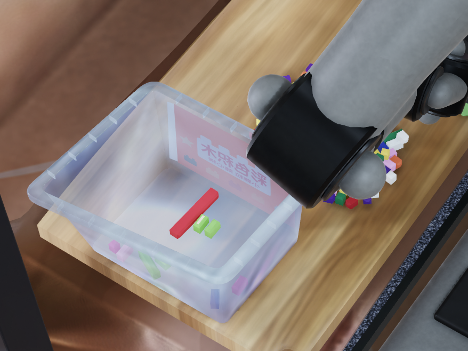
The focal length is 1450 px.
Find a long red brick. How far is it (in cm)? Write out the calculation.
Pixel: (177, 229)
Opposite edges: (172, 235), (216, 190)
Apparent span = √((216 - 172)² + (235 - 190)²) = 63 px
True span ≈ 6.7 cm
Depth = focal length · true span / apparent span = 1450 · 6.7 / 63 = 154.2 cm
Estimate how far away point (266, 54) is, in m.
1.583
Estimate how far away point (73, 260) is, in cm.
146.5
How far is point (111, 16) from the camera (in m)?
2.261
